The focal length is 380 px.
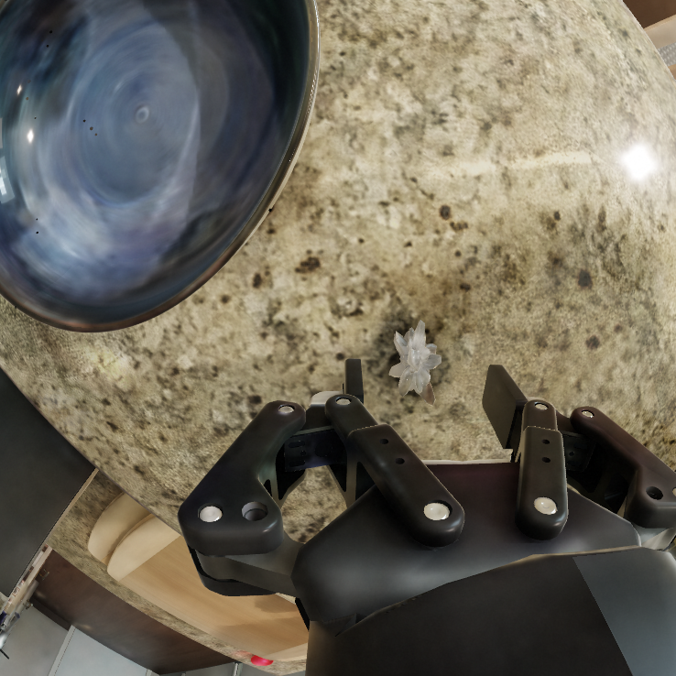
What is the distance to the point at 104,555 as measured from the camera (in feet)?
1.418

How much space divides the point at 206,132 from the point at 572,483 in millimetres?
215

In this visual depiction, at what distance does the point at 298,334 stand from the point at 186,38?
16.9 cm

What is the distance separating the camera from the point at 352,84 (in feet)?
0.511

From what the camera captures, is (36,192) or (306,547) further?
(36,192)

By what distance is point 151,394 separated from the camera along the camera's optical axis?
0.217 metres

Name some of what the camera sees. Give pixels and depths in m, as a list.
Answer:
- bowl (121, 94): 0.146 m

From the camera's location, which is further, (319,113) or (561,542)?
(319,113)

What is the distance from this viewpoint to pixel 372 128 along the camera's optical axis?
163 mm

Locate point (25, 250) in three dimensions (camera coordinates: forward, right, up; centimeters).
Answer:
(14.5, -16.0, 4.6)

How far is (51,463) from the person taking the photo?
25.1 centimetres

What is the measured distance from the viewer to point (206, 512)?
0.074m

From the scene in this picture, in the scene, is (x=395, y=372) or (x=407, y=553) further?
(x=395, y=372)

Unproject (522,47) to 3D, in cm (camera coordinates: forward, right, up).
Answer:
(14.2, 9.4, 15.4)

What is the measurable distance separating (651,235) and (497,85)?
130 millimetres

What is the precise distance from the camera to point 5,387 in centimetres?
24.4

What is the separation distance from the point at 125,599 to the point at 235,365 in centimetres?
64.8

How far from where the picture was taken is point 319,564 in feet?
0.214
